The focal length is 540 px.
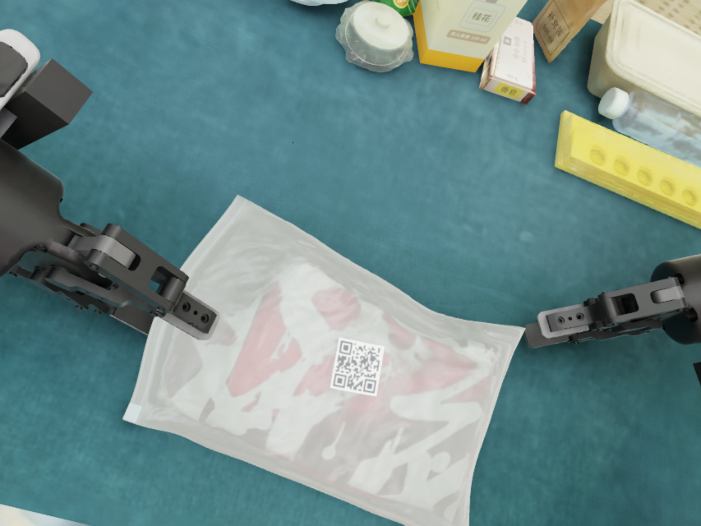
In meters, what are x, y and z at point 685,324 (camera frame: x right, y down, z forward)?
(0.282, 0.051, 0.444)

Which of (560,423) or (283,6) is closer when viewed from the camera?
(560,423)

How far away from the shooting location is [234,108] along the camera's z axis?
1.699 ft

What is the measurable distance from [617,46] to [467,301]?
368 mm

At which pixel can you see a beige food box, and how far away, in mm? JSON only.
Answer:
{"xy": [600, 72], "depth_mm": 631}

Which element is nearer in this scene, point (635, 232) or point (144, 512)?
point (144, 512)

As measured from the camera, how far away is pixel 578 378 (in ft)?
1.706

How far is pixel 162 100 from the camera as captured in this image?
500 mm

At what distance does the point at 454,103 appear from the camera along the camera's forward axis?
0.596 meters

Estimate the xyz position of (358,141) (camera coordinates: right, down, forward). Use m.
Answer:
(0.009, -0.122, 0.544)

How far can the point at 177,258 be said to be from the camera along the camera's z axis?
0.455m

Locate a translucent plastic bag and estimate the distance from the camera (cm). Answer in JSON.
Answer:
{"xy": [352, 408], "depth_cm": 39.6}

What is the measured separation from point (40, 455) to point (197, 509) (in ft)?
0.373

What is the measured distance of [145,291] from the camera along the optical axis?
31.1 cm

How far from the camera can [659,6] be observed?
1056 millimetres

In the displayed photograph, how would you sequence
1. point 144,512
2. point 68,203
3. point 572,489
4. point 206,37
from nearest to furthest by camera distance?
1. point 144,512
2. point 68,203
3. point 572,489
4. point 206,37

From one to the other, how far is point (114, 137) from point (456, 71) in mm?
370

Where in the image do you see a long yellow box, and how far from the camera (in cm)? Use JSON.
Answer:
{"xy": [690, 200], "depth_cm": 62.2}

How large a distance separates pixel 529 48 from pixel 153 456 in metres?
0.571

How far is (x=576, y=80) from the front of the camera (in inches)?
26.17
